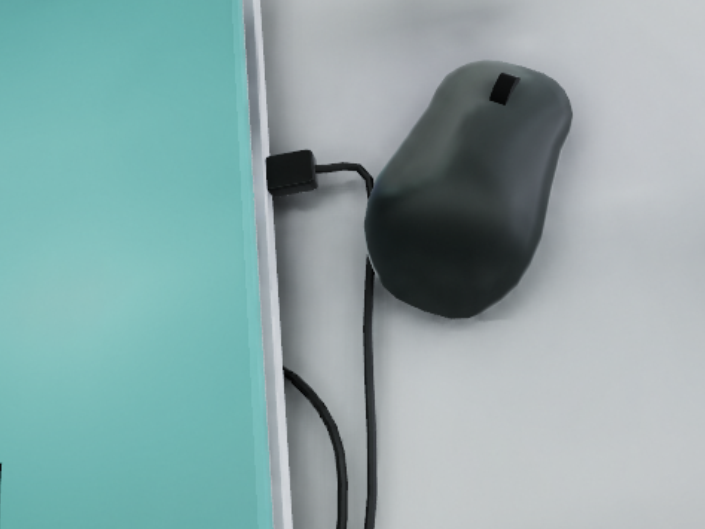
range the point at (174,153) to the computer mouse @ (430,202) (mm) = 93
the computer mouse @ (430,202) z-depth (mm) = 211
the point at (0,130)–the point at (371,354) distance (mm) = 156
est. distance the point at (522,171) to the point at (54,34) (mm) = 187
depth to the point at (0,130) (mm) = 262
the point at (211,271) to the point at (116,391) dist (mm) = 43
